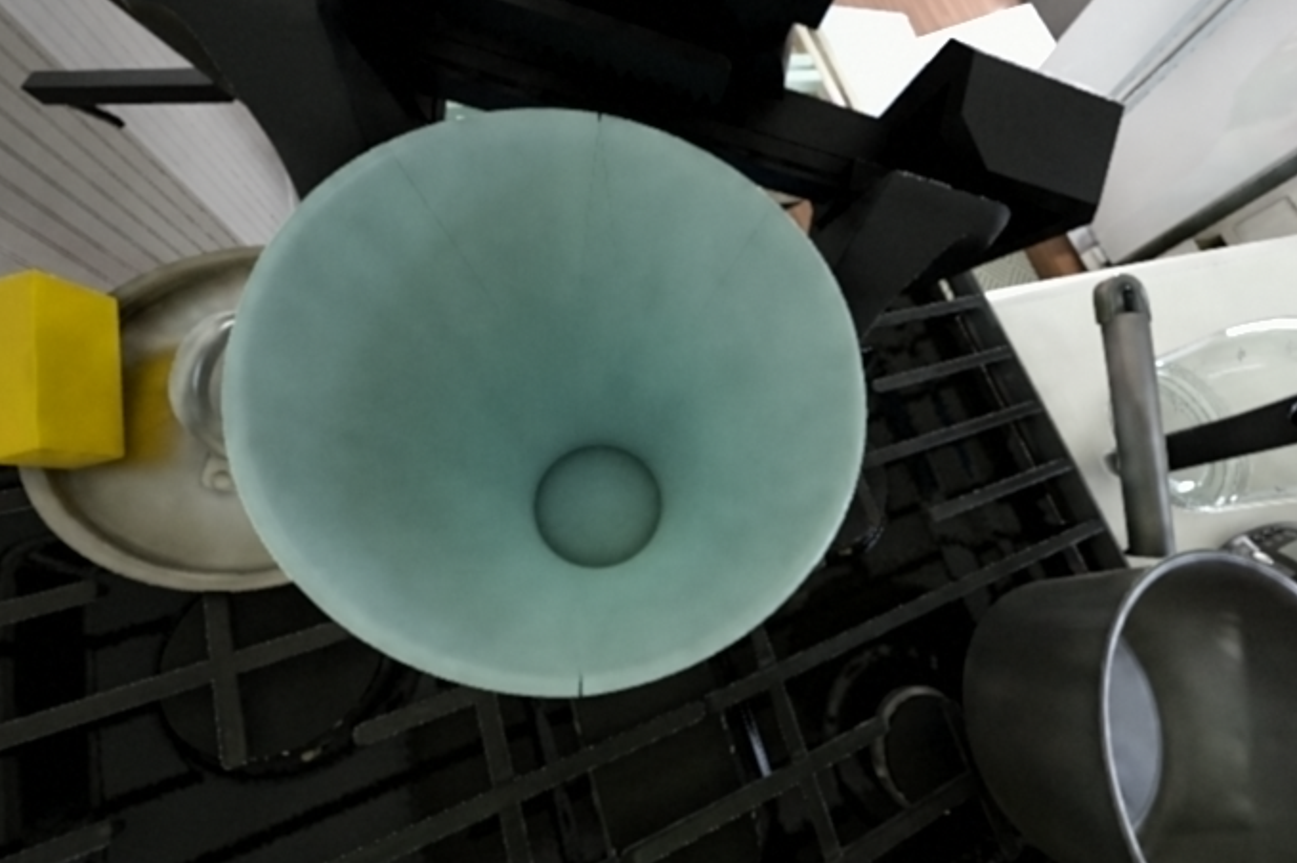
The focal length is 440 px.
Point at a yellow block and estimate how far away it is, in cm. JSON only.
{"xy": [25, 384], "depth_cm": 18.5}
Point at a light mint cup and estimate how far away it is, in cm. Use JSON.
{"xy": [677, 413], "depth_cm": 14.3}
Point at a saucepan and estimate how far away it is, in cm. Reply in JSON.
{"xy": [1141, 757], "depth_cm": 28.3}
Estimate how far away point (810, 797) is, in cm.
24.1
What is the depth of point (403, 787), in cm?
25.1
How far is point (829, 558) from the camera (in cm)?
34.3
